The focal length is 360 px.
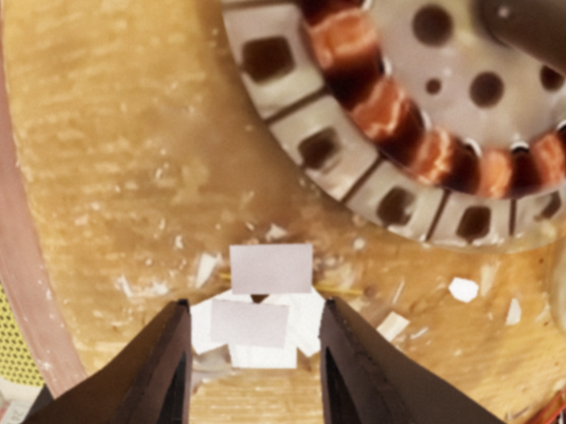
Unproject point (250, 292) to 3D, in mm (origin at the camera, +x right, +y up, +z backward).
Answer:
(-10, -25, -111)

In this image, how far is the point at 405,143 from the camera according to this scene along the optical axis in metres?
0.078

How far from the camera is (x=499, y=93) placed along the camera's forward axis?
74 mm

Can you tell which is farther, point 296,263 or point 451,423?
point 296,263

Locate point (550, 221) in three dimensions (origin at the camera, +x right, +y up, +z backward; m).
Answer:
(0.083, -0.001, -0.092)

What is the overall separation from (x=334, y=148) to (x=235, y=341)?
2.77 inches

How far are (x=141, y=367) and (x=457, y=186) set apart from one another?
0.082 m

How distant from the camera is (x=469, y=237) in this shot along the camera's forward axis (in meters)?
0.095

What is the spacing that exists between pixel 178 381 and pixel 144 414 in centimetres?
3.5

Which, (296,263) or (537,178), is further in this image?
(296,263)

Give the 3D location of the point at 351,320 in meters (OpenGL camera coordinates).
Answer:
(0.016, -0.025, -0.080)

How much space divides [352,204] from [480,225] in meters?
0.039

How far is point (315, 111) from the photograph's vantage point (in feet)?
0.267

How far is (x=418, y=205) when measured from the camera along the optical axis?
92 millimetres

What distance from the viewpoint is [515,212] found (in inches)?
3.58

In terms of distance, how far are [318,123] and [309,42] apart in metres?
0.019

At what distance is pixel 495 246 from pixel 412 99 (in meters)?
0.052

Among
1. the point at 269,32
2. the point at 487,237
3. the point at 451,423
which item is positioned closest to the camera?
the point at 451,423

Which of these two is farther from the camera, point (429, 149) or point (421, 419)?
point (429, 149)

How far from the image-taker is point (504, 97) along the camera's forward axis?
0.075 meters

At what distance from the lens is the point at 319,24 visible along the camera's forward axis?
0.065 metres

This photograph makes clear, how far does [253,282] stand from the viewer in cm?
11.0

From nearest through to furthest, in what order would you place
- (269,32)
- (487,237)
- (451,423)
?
(451,423)
(269,32)
(487,237)
